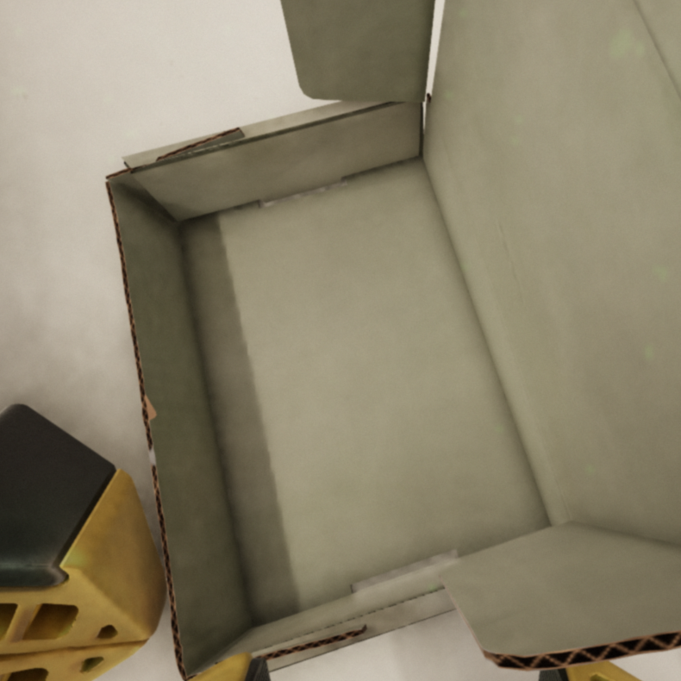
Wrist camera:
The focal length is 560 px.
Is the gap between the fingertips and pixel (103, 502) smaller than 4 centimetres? Nope
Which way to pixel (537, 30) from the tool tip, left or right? right
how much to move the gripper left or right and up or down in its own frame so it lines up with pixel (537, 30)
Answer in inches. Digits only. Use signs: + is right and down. 0.9, -4.1
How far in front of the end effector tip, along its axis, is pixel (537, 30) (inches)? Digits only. 1.7
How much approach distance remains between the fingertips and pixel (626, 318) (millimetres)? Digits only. 15
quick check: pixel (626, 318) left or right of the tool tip right
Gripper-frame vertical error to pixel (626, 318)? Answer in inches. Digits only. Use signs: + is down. -2.5
